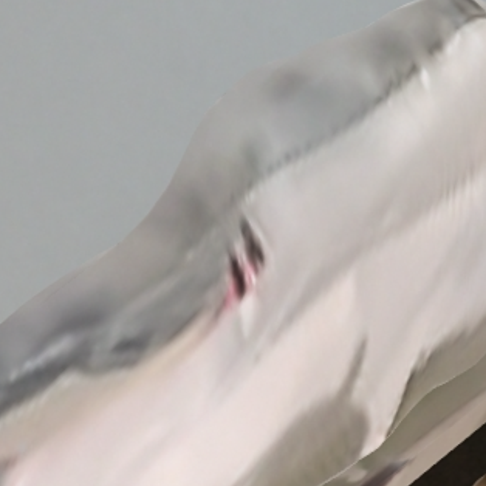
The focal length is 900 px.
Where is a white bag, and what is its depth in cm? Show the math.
Location: (212, 395)
Opposite edges: (175, 170), (387, 437)
Apparent size = sqrt((387 - 175)**2 + (437 - 170)**2) = 341 px
Physical size ~ 16.4 cm
Distance from the camera = focal length * physical size / apparent size = 900 * 16.4 / 341 = 43.3 cm
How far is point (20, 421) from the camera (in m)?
0.38
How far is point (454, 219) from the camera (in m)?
0.45
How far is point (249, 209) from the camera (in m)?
0.40
